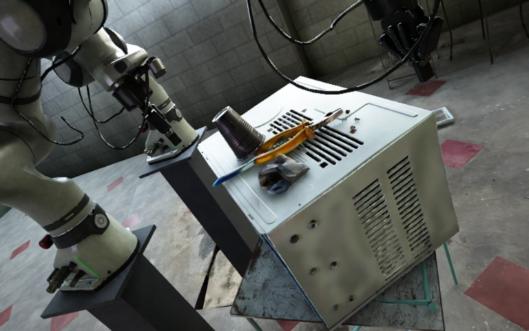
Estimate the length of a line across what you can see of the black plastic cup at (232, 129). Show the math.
True span: about 11.3 cm
Endpoints: (217, 114), (255, 152)
Span in the image = sqrt((255 - 217)^2 + (152 - 114)^2) = 54 px
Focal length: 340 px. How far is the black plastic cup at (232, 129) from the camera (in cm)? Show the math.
Depth = focal length * true span / span in the image = 340 * 11.3 / 54 = 71.1 cm
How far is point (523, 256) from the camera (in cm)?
140.2
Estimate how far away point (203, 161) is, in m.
1.362
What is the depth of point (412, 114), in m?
0.569
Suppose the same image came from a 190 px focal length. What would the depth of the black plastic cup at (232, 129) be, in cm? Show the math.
Depth = focal length * true span / span in the image = 190 * 11.3 / 54 = 39.8 cm
